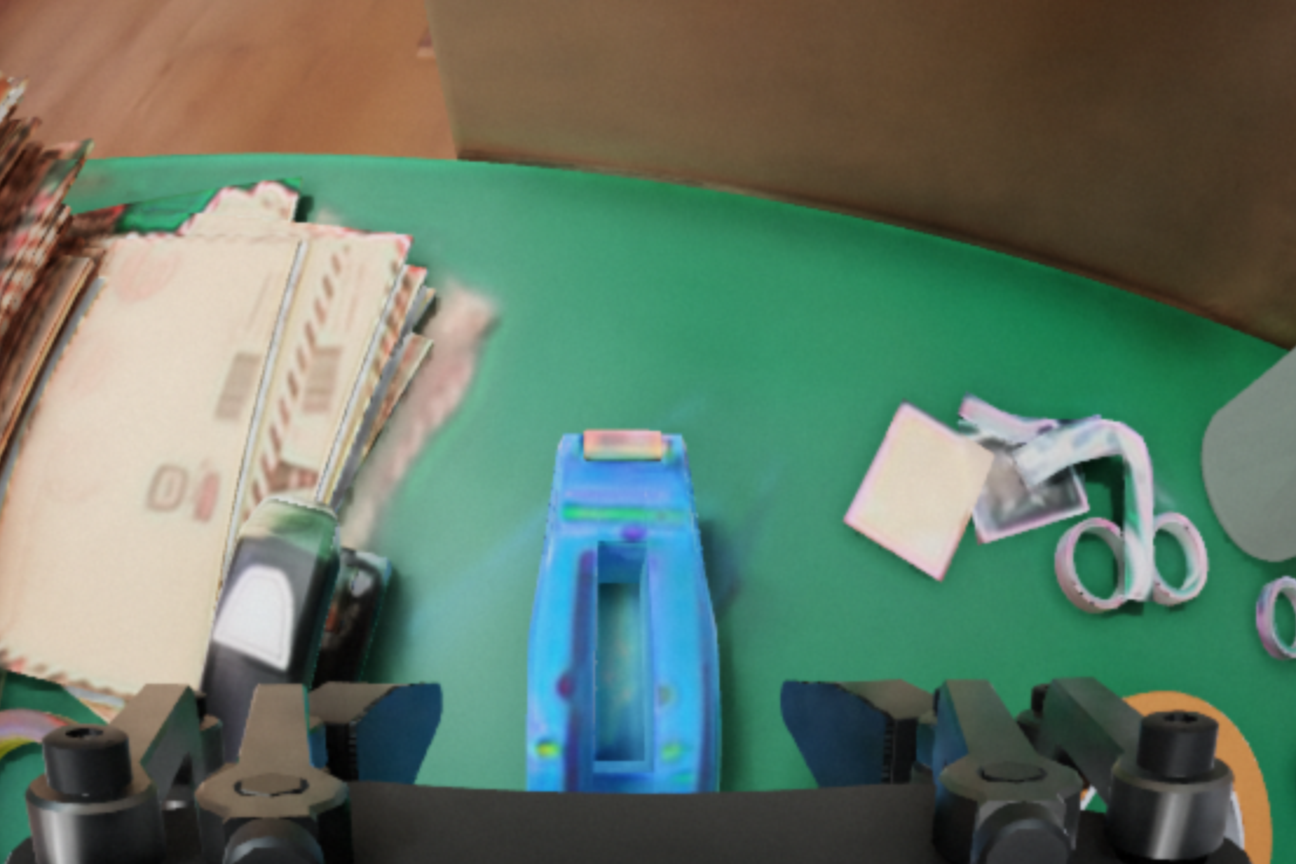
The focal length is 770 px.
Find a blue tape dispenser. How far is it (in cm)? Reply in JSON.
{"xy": [622, 701], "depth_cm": 21.7}
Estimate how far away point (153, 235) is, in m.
0.270
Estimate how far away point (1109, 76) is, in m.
0.196
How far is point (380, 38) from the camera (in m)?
1.322
